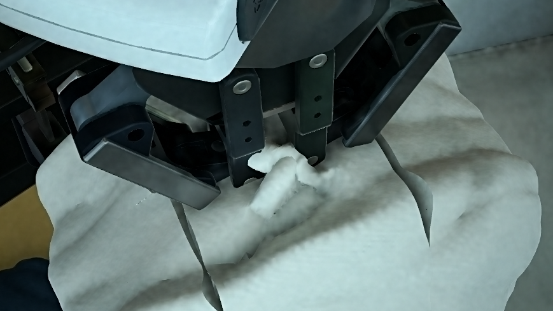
Input: how far the point at (451,182) from the point at (402,13)
[A] 5.1 in
[B] 1.2 in
[C] 0.6 in
[D] 2.5 in
Output: [D]
Input: is the point at (402,13) closer than 7 in to the camera
[A] Yes
[B] No
Output: [B]
Input: Say how far the point at (210,215) is from the point at (230,292).
[A] 2.1 in
[B] 1.3 in
Output: [B]
